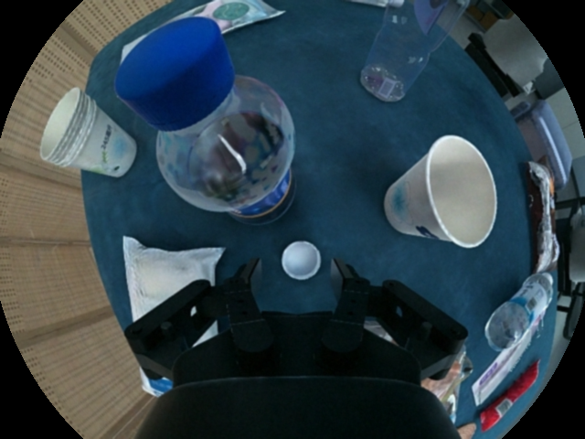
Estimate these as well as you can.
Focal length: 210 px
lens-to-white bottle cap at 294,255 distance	178 millimeters
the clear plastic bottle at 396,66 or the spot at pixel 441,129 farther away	The spot at pixel 441,129
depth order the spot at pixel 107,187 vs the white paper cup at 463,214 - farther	The spot at pixel 107,187
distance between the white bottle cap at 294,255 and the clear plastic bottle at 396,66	197 millimeters
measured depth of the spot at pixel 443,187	154 millimeters
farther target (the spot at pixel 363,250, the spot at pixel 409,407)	The spot at pixel 363,250
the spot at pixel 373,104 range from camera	193 millimeters
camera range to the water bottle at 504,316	135 millimeters
